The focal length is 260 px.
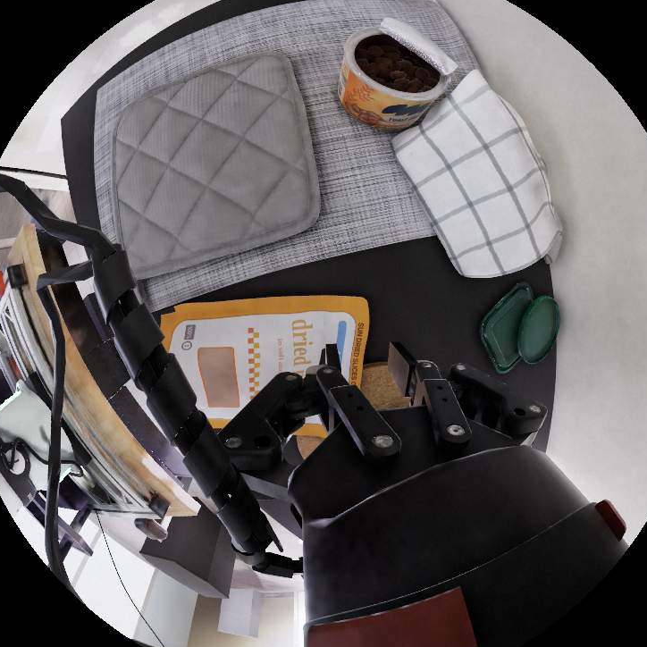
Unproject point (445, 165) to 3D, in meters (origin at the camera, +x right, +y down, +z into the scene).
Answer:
(0.100, -0.131, 0.167)

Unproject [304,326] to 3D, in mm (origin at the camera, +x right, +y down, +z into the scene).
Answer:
(-17, 3, 223)

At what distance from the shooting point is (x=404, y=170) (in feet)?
0.63

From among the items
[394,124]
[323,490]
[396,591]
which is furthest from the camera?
[394,124]

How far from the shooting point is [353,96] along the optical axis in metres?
0.15

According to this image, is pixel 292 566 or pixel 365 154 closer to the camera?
pixel 292 566

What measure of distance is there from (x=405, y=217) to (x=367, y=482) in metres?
0.21

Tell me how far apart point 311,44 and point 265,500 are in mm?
576

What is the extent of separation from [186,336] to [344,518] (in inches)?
7.98

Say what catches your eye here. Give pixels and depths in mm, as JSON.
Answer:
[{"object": "grey quilted pot holder", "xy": [229, 172], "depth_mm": 181}, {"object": "open orange container", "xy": [393, 109], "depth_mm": 144}, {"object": "angular green container", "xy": [509, 310], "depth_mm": 231}, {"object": "white checkered cloth", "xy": [469, 189], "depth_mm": 165}, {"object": "oval green lid", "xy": [533, 349], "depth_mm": 243}]

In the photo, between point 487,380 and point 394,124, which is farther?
point 394,124

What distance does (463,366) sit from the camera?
12.1 cm

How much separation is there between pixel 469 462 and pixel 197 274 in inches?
9.47

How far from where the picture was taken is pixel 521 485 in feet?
0.09

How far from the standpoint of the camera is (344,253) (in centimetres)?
21.6

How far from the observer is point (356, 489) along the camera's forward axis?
0.06 meters

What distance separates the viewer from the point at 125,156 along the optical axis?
0.543 feet

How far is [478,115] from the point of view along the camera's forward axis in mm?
116
